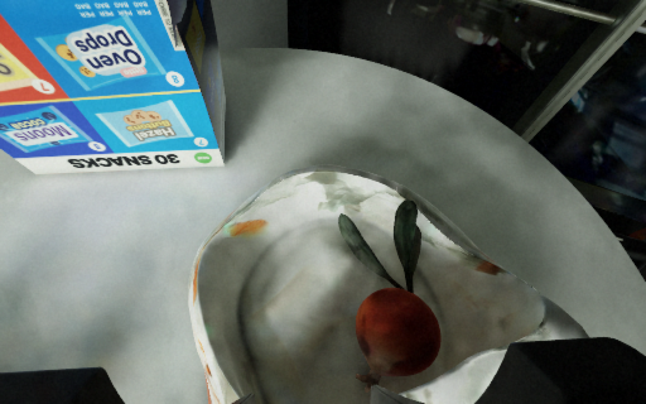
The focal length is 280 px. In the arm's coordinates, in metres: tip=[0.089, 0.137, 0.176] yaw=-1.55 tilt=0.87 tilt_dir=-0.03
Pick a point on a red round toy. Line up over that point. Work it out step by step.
Red round toy: pixel (390, 323)
Spot straight below the gripper: (304, 392)
Offset right in the image ≈ 0.070 m
Offset up in the image ≈ 0.044 m
Image right, in the arm's axes = (cos(yaw), sin(yaw)) = (cos(-1.55), sin(-1.55)) = (0.021, -1.000)
Image up, in the arm's axes = (-sin(yaw), cos(yaw)) = (1.000, 0.021)
Move = offset right × image right + offset up × image up = 0.070 × (0.021, -1.000) + 0.044 × (1.000, 0.021) = (0.045, -0.069) m
Target = tip + move = (0.089, 0.137) + (0.045, -0.069) = (0.134, 0.068) m
Length of the move = √(0.045² + (-0.069)²) = 0.082 m
Already lined up (within 0.02 m)? 0.082 ≥ 0.02, so no
